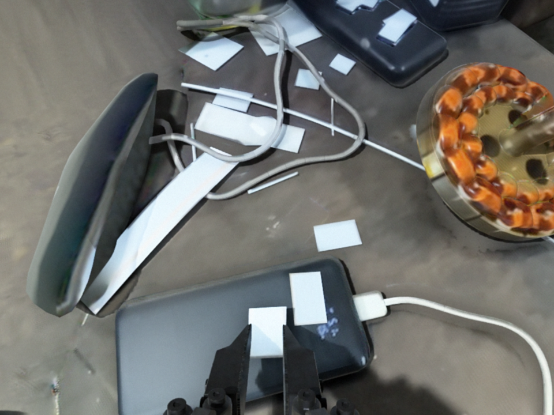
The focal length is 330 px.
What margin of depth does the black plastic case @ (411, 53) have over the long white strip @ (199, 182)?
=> Around 0.038 m
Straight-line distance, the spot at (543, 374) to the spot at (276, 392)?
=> Around 0.152 m
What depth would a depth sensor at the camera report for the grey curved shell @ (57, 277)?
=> Around 0.178 m
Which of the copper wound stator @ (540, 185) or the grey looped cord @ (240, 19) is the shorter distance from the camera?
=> The copper wound stator
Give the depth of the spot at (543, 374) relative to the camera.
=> Around 0.189 m
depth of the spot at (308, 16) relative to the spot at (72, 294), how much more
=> Around 0.132 m
